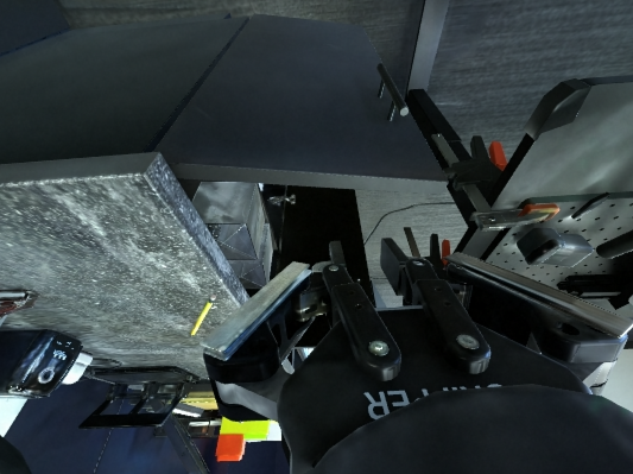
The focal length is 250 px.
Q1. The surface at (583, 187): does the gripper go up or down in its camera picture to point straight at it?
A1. Up

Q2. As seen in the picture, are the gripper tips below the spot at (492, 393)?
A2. Nope

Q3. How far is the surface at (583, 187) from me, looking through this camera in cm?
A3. About 32.6 cm

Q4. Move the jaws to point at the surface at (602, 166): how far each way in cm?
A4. Right 31.8 cm, up 4.1 cm

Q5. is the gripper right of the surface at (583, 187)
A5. Nope

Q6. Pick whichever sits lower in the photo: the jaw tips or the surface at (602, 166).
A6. The jaw tips

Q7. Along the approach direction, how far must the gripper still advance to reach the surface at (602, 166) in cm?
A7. About 15.0 cm

